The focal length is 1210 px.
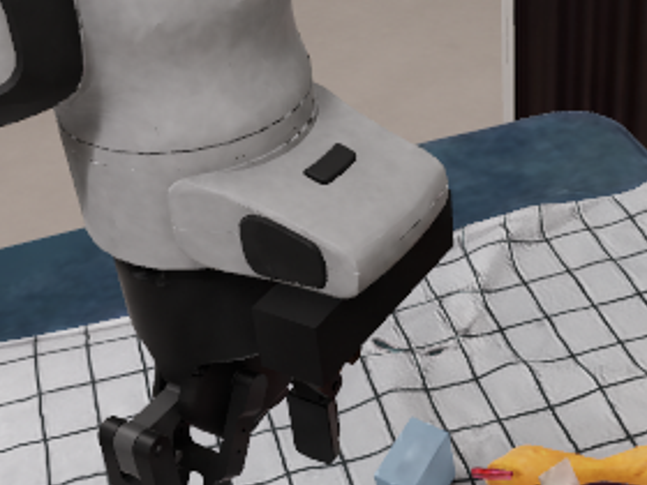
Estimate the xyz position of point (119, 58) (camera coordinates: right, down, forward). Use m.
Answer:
(-0.061, -0.055, 0.377)

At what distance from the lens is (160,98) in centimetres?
38.4

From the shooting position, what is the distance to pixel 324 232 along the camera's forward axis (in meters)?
0.38

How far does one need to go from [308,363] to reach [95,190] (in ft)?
0.30

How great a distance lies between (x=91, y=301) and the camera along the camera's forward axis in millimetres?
996

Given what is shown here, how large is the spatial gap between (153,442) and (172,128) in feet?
0.39

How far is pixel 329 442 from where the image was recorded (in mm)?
556

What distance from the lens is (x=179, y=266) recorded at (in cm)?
41.6

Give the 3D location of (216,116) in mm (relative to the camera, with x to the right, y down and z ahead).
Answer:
(-33, -39, 388)

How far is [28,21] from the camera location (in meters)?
0.35

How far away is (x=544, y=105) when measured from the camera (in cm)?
160.2

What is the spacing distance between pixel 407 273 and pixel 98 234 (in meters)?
0.11

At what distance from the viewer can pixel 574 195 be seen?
1.05 metres

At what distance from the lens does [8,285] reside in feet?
3.37

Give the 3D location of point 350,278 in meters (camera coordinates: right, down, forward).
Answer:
(0.008, 0.011, 0.384)

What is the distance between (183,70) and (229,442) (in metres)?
0.16
